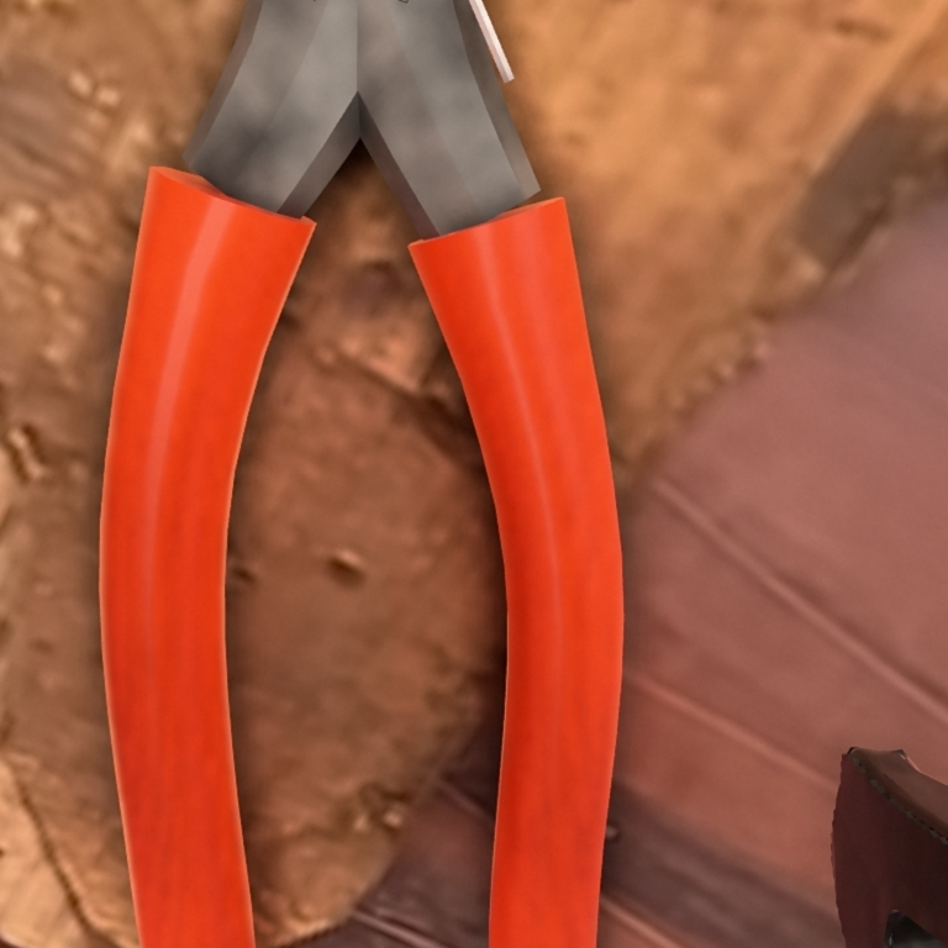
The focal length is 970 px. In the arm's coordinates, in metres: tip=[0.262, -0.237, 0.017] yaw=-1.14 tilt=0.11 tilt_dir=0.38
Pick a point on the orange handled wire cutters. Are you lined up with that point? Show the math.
Orange handled wire cutters: pixel (159, 628)
Where the gripper would land: (414, 672)
Gap right in the picture ≈ -0.025 m
Gap up in the picture ≈ 0.012 m
Picture right, in the arm's axes = (cos(yaw), sin(yaw)) = (cos(-1.14), sin(-1.14)) = (0.418, -0.909)
Picture up, in the arm's axes = (-sin(yaw), cos(yaw)) = (0.909, 0.418)
Move = gap right × picture right + gap up × picture up = -0.025 × (0.418, -0.909) + 0.012 × (0.909, 0.418) = (0.000, 0.028) m
New position = tip + move = (0.262, -0.237) + (0.000, 0.028) = (0.262, -0.209) m
Distance to move = √(0.000² + 0.028²) = 0.028 m
Lined up (within 0.02 m)? 0.028 ≥ 0.02, so no
